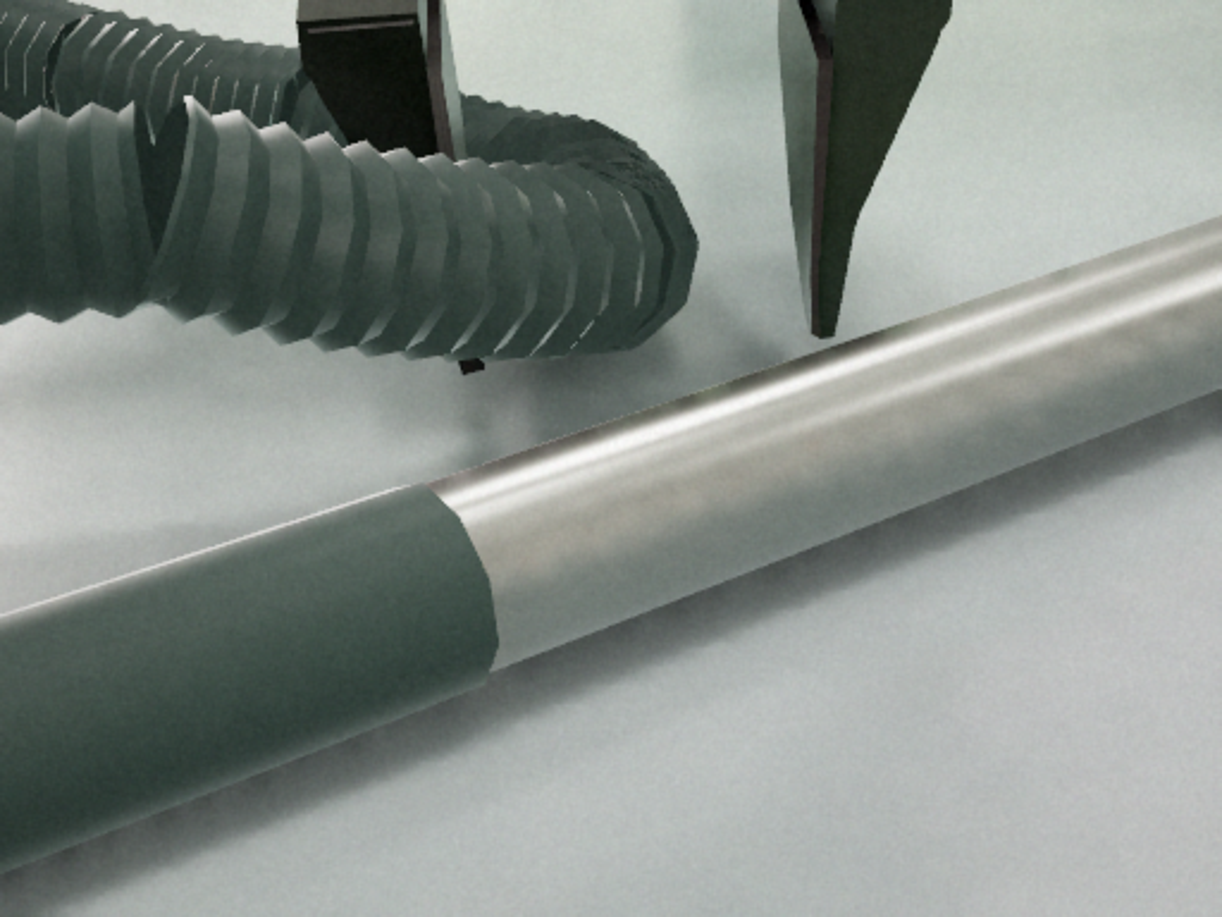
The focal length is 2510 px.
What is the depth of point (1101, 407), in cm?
44.2
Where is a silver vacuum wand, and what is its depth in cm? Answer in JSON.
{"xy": [753, 457], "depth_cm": 40.1}
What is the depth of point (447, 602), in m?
0.37
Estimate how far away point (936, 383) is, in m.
0.42
